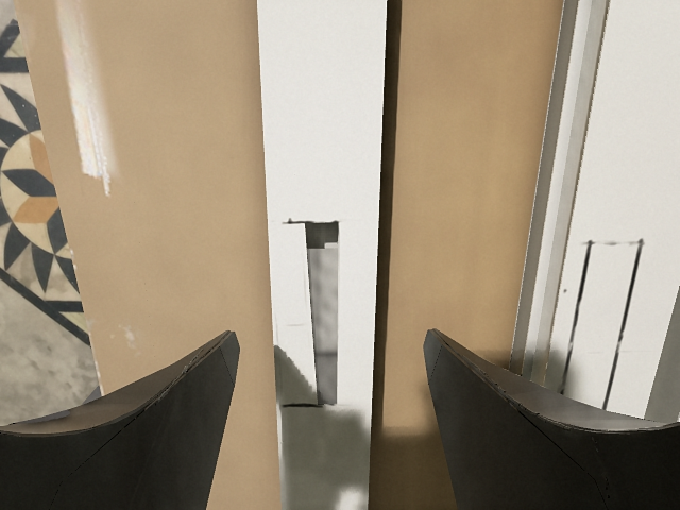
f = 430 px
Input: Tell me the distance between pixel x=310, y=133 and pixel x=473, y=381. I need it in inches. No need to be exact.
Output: 4 inches
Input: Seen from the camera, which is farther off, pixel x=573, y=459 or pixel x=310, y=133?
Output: pixel x=310, y=133
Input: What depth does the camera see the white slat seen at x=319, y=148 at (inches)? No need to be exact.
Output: 6 inches
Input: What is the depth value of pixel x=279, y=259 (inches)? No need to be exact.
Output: 7 inches
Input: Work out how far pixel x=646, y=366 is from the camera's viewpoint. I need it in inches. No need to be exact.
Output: 6 inches
